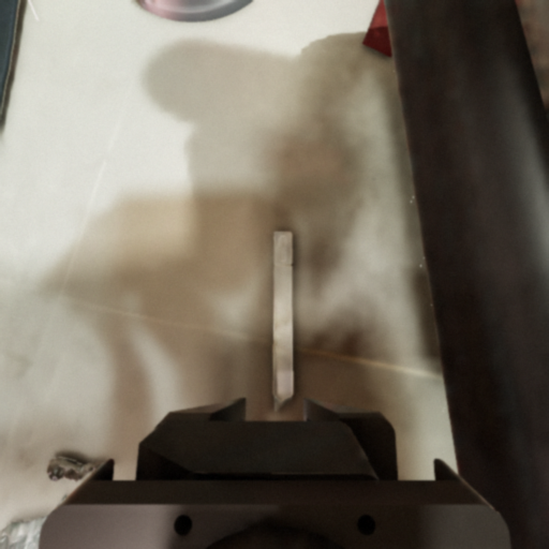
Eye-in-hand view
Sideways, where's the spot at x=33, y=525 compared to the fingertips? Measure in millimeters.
205 millimeters left
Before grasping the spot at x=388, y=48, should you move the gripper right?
Yes
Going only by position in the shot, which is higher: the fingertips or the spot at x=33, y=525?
The fingertips
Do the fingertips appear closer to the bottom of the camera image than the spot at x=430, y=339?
Yes
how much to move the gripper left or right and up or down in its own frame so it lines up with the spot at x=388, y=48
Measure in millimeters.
136 millimeters right; 372 millimeters up
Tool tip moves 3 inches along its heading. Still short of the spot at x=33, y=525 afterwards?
No
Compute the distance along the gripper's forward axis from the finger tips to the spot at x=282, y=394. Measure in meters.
0.041 meters
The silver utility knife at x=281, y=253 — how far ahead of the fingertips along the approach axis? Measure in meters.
0.043 meters
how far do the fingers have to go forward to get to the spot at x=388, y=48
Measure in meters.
0.055 meters
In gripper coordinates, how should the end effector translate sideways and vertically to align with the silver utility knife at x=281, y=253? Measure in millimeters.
7 millimeters right; 121 millimeters up
